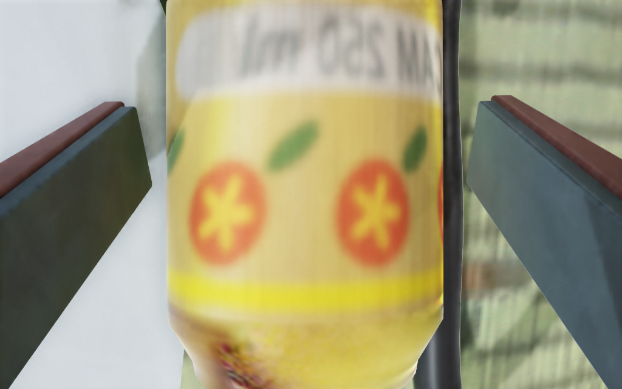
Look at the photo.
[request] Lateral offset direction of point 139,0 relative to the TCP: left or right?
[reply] left
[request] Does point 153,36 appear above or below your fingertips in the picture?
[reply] above
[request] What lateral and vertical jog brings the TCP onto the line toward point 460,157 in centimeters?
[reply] 4.4 to the right, then 1.3 down
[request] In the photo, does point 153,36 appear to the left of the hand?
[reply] yes
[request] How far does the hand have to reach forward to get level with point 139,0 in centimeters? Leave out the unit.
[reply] 0.7
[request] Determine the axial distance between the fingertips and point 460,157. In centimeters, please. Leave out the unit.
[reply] 1.4
